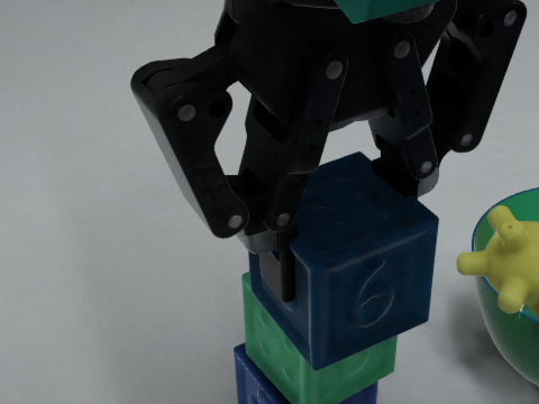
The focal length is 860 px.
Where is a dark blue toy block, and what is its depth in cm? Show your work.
Location: (387, 256)
Opposite edges: (289, 340), (412, 195)
Size in the image = sqrt((412 - 289)^2 + (340 - 195)^2) = 190 px
Physical size ≈ 7.4 cm
Distance from the camera = focal length * physical size / size in the image = 860 * 7.4 / 190 = 33.5 cm
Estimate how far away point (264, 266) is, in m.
0.330
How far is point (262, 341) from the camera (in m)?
0.411
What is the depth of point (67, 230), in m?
0.698
